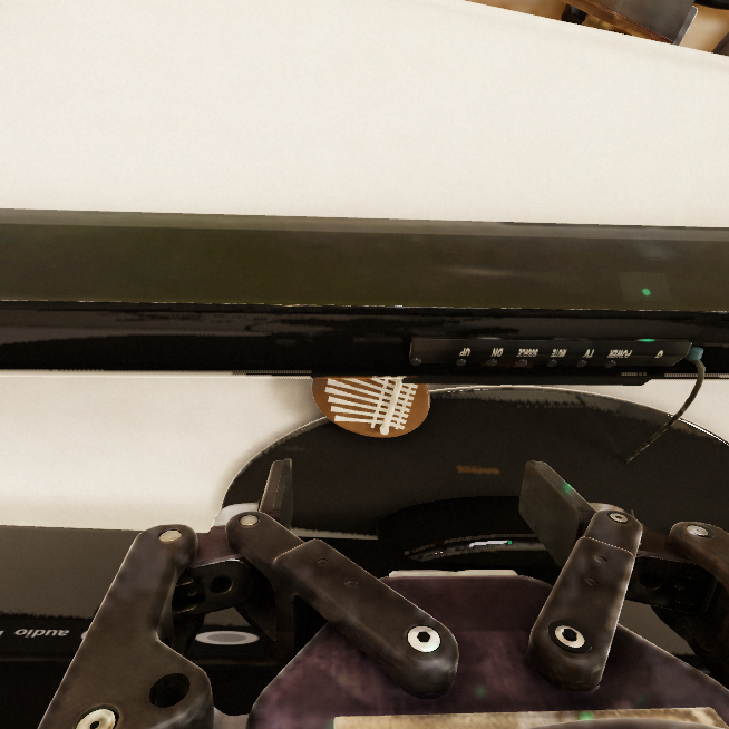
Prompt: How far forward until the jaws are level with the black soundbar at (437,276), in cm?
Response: Estimated 3.0 cm.

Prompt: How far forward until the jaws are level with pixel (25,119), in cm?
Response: Estimated 9.6 cm.

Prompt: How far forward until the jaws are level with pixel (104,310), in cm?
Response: Estimated 2.3 cm.

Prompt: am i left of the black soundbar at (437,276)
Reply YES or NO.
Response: YES

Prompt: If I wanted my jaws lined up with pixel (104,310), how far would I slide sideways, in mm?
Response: 115 mm to the left.

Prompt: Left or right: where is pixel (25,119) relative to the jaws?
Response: Pretty sure it's left.

